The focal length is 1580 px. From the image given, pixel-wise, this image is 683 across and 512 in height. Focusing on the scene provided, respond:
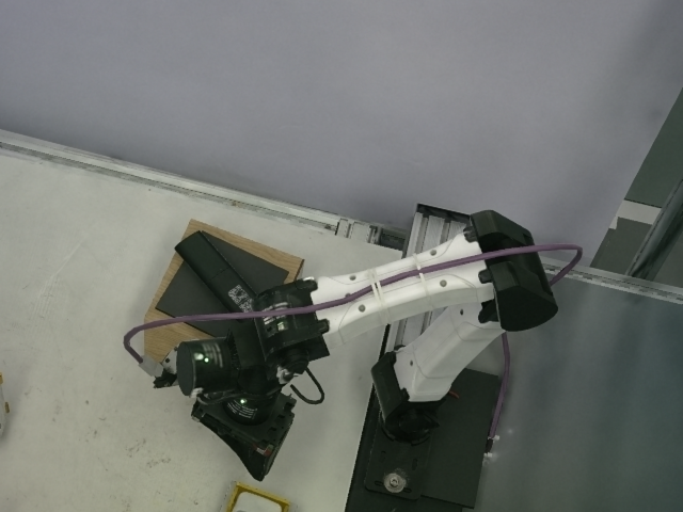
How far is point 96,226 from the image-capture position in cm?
206.2

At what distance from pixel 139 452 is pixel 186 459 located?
0.188 feet

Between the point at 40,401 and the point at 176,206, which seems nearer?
the point at 40,401

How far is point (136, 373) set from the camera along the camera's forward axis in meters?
1.97

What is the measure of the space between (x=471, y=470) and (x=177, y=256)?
446mm

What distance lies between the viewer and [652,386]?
2034 millimetres

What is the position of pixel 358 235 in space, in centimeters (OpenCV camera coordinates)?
(2.2, -2.8, 211.2)

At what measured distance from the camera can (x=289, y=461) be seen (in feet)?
6.35

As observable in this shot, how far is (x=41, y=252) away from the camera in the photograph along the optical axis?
2.04 m

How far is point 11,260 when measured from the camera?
2026 millimetres

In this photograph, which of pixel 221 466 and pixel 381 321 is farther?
pixel 221 466

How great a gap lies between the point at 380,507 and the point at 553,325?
34.4 cm

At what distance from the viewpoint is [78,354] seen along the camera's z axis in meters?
1.97

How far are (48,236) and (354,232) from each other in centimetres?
40.3

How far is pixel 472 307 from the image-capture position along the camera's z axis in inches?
66.65

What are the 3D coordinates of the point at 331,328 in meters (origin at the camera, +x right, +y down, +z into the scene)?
(-0.010, 0.072, 1.583)

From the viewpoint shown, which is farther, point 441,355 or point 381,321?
point 441,355
